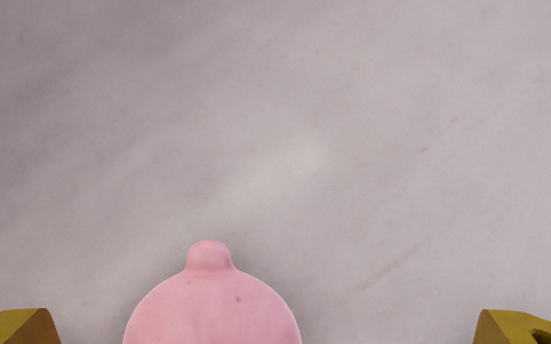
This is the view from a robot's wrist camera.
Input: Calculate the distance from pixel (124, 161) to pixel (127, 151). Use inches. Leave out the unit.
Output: 0.1
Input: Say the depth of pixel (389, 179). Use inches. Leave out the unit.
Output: 5.7
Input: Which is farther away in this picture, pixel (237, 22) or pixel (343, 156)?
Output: pixel (237, 22)
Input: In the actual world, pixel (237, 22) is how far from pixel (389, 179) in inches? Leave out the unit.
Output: 2.3
